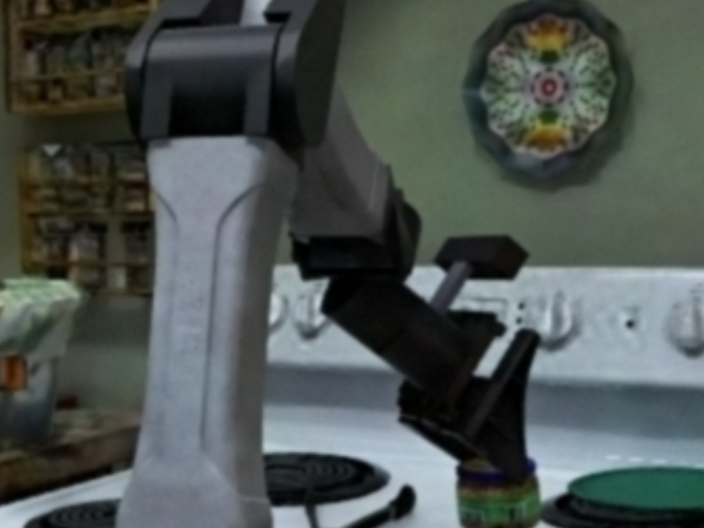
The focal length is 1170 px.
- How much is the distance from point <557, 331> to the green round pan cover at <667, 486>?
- 0.22 m.
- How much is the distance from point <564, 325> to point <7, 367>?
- 0.62 m.
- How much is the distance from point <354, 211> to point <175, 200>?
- 0.22 m.
